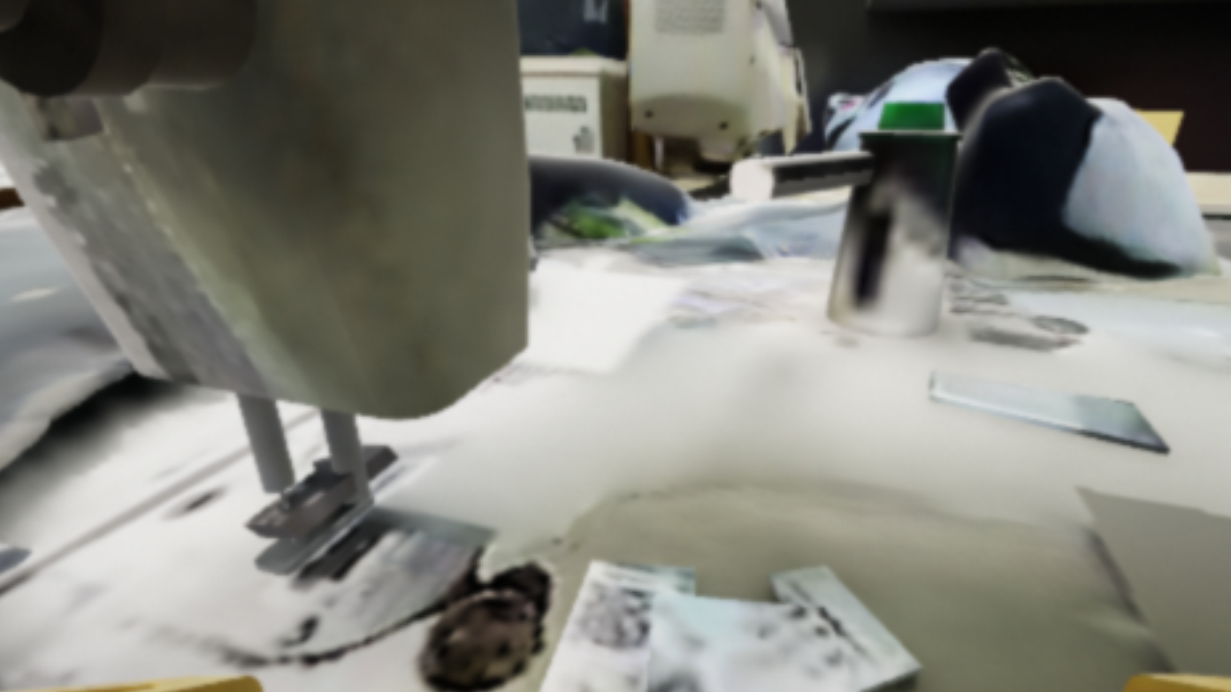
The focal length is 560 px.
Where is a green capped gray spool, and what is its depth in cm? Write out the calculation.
Position in the image: (903, 231)
Opposite edges: (879, 336), (918, 101)
Size in pixels = sqrt((918 - 879)^2 + (336 - 101)^2) = 238 px
True size: about 12.4 cm
Distance from the camera = focal length * true size / size in pixels = 560 * 12.4 / 238 = 29.2 cm
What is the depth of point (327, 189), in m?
0.08
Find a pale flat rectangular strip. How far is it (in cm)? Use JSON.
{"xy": [1136, 430], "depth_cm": 21.5}
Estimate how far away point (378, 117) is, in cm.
8.4
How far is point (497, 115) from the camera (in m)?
0.11
